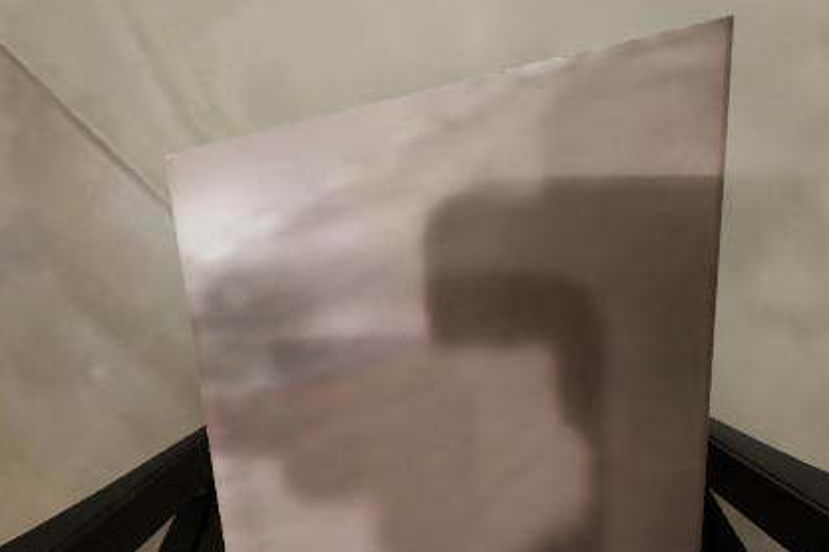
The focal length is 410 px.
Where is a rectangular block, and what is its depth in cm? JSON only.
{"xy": [408, 453], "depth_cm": 4.6}
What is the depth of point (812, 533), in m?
0.053
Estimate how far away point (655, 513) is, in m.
0.049
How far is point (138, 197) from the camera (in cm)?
10.6
